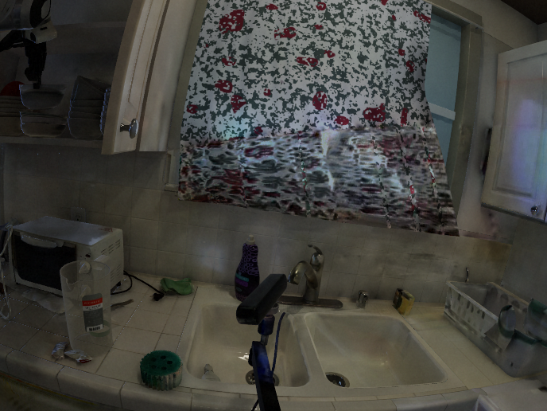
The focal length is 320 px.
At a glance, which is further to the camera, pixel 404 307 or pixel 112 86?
pixel 404 307

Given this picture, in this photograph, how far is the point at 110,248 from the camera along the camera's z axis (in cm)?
93.4

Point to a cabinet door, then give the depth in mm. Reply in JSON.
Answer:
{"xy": [148, 16], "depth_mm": 495}

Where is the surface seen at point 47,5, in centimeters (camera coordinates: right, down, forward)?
(-55.4, -50.0, 54.7)

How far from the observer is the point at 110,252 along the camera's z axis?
935 millimetres

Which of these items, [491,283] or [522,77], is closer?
[522,77]

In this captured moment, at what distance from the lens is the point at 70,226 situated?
935mm

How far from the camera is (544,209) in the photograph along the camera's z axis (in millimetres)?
836

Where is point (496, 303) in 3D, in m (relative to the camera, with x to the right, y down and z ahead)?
(0.975, 0.410, 1.123)

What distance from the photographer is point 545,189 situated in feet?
2.75

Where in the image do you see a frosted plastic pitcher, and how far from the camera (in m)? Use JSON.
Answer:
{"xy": [95, 333], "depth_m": 0.626}

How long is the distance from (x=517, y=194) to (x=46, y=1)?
1608 mm

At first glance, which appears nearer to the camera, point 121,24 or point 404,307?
point 121,24

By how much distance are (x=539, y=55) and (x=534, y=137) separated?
0.35 m

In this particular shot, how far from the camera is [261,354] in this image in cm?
49.0

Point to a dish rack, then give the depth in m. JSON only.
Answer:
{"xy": [511, 326], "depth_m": 0.745}

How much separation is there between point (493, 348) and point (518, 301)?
31.9 centimetres

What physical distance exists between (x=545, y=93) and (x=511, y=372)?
0.99m

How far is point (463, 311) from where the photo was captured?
103.4cm

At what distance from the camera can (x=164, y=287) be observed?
3.431 feet
